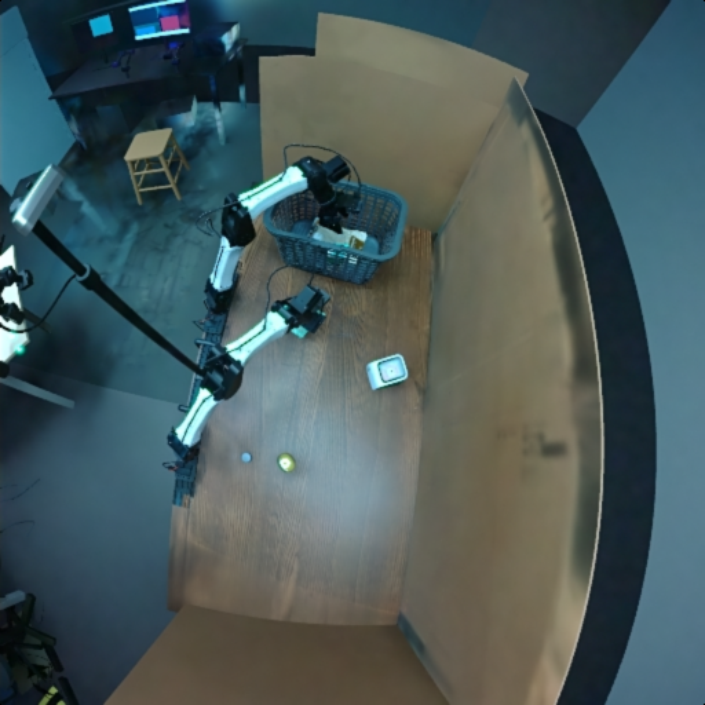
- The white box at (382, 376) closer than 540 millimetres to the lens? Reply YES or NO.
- NO
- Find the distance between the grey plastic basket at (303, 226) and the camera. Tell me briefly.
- About 1287 millimetres.
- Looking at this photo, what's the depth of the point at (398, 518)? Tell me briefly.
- Looks like 1050 millimetres.
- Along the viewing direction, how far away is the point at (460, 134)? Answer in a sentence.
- The depth is 896 millimetres.
